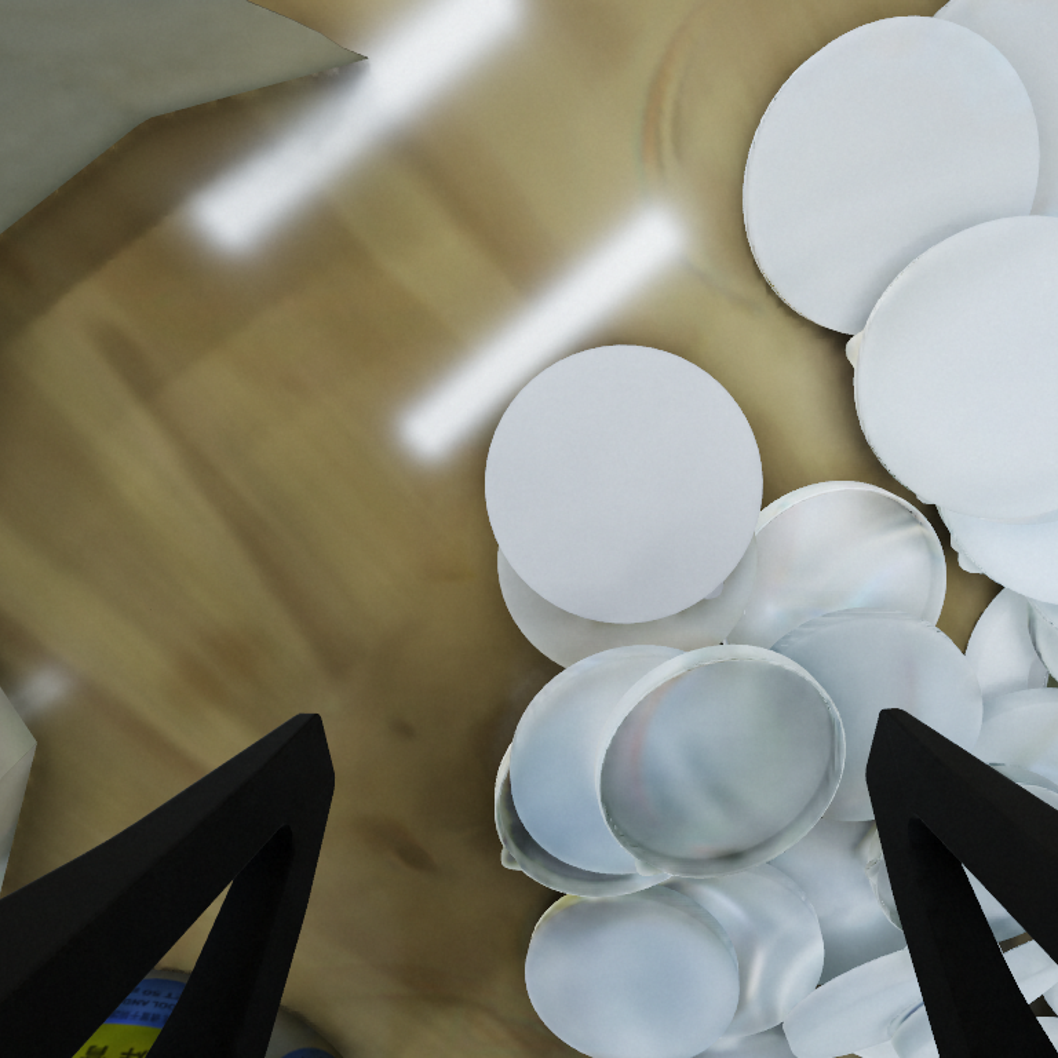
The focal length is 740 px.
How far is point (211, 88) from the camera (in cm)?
11.9
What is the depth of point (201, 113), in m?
0.125
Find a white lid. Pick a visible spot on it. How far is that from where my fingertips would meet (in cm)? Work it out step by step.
Where the fingertips would meet: pixel (604, 743), depth ≈ 10.8 cm
White lid: pixel (631, 470), depth ≈ 14.4 cm
Ahead = object depth - fingertip depth = 14.4 - 10.8 = 3.6 cm
Right of the fingertips ≈ 0.4 cm
Down from the fingertips ≈ -4.3 cm
Straight-line distance = √(ahead² + right² + down²) = √(3.6² + 0.4² + (-4.3)²) = 5.6 cm
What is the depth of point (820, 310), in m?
0.146
